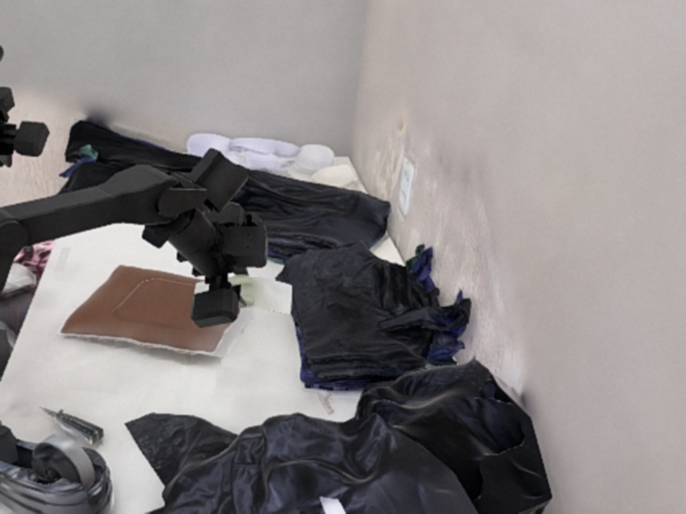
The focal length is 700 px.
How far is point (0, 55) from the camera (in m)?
1.162
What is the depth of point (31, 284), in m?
1.791
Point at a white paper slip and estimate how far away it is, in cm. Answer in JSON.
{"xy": [269, 295], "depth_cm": 106.6}
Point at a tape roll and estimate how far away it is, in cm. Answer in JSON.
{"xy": [69, 465], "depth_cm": 83.6}
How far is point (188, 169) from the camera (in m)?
1.785
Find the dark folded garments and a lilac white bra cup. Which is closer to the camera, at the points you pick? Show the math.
Dark folded garments: at (365, 367), depth ≈ 111.3 cm
Lilac white bra cup: at (245, 143), depth ≈ 194.8 cm
Depths: 111.3 < 194.8
Closer to the camera: dark folded garments
